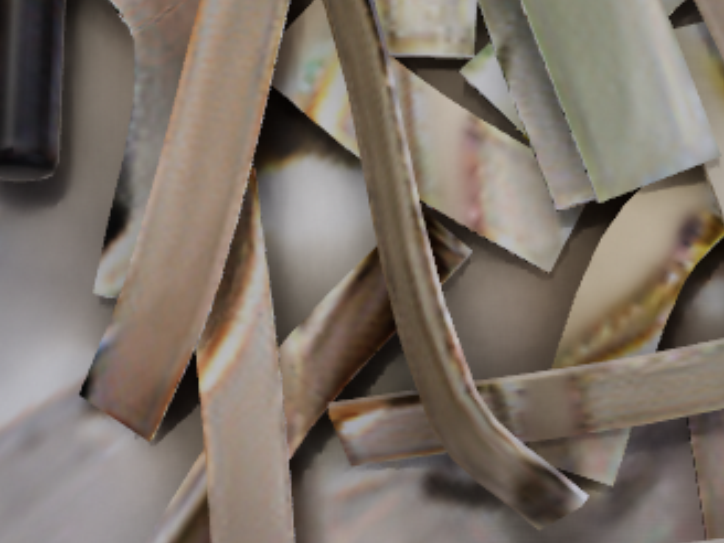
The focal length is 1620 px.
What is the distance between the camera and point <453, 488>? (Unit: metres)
0.235 m
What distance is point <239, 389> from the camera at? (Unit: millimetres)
230 mm
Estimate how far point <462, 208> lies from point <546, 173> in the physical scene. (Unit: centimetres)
1.3 cm
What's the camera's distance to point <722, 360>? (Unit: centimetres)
21.8 cm
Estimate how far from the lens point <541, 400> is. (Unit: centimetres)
22.3 cm
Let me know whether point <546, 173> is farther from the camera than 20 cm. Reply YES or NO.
YES
